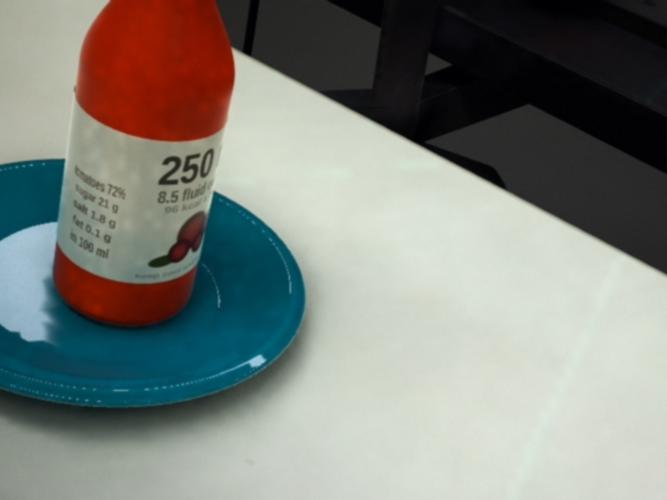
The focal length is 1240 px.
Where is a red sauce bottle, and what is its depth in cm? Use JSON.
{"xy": [132, 57], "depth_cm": 25.6}
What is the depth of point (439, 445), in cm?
29.2
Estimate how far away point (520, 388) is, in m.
0.31
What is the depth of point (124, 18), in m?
0.26
